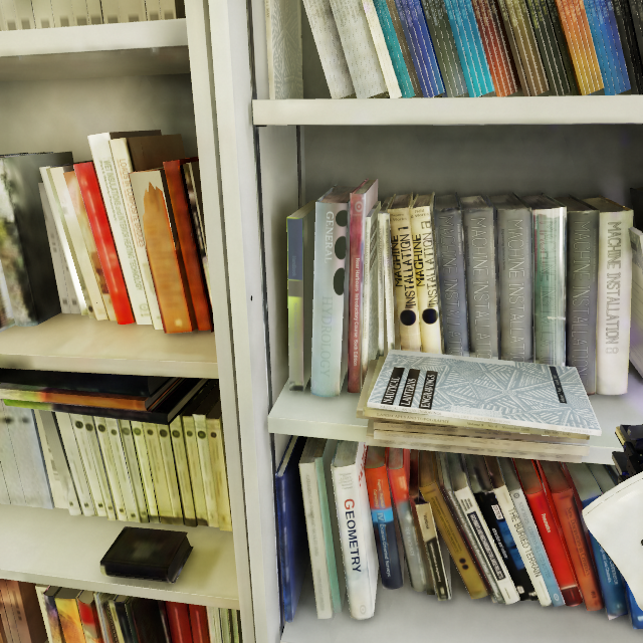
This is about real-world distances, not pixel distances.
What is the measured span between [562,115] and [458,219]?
203 millimetres

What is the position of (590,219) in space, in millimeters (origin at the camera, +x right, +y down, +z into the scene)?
(337, -128, 700)

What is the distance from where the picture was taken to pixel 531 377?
2.309ft

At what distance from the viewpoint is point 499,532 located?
34.70 inches

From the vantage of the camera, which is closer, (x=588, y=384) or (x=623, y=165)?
(x=588, y=384)

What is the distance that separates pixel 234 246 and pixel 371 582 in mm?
597

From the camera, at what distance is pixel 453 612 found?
0.909 metres

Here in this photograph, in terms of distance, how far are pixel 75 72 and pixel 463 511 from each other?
89.1 cm

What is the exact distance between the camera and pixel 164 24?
0.585m

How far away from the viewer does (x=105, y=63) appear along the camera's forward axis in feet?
2.384

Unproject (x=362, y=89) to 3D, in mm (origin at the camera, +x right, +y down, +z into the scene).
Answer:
(49, -281, 676)

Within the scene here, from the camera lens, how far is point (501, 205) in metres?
0.767

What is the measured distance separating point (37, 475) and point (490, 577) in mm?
833

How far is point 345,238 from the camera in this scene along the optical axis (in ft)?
2.285

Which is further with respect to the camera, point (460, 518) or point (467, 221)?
point (460, 518)

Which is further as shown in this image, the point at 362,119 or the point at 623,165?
the point at 623,165

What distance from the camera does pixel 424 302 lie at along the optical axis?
0.778 metres
